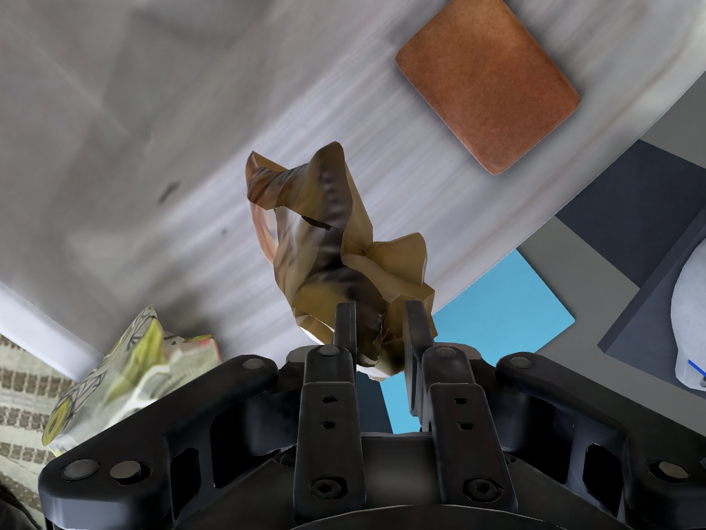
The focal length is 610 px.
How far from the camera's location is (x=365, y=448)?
0.120 m

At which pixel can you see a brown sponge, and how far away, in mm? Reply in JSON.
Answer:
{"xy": [500, 73], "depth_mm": 384}

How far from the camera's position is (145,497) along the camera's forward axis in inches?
4.15

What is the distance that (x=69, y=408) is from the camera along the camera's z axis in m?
0.393

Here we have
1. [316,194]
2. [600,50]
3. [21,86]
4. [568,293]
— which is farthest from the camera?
[568,293]

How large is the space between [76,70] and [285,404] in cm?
54.5

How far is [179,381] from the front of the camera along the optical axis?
0.398 m

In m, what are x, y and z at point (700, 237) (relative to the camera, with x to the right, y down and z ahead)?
(0.245, -0.019, 0.432)

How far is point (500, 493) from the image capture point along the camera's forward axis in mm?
98

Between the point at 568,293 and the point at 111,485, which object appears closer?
the point at 111,485

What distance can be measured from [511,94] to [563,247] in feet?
3.213

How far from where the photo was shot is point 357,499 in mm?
97

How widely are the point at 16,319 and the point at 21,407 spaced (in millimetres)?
196

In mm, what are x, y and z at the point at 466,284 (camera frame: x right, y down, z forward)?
(79, 14, 427)

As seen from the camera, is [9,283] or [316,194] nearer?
[316,194]

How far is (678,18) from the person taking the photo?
14.79 inches

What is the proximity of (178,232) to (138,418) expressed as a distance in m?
0.323

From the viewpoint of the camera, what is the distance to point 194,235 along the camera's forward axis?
1.419 ft
